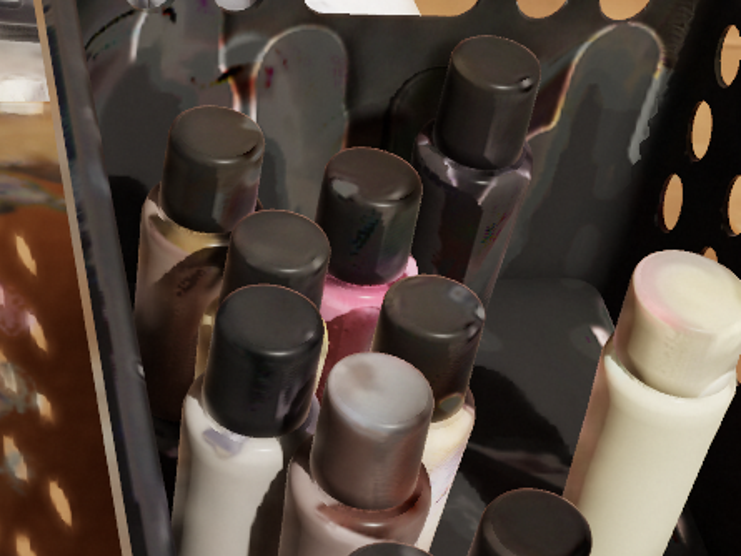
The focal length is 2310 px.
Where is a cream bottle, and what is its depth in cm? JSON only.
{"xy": [630, 458], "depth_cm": 51.4}
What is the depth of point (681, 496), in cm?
52.8
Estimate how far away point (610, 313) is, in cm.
63.6
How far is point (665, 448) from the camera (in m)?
0.509
